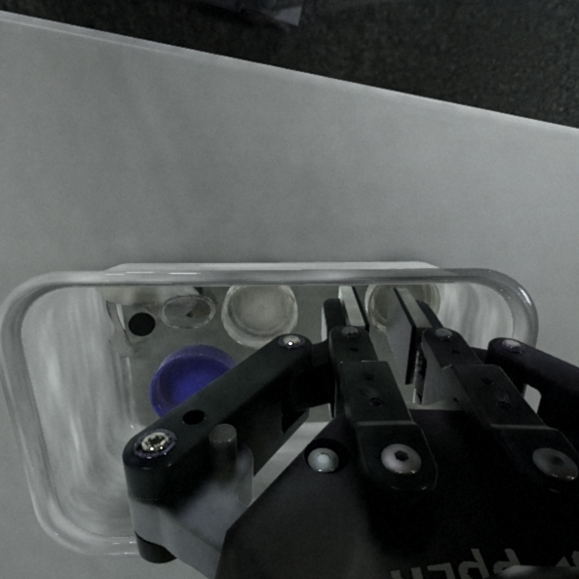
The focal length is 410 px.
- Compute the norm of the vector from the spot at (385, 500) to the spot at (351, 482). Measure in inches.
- Around 0.4 in, point to point.
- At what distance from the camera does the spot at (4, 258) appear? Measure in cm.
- Approximately 17.3 cm.
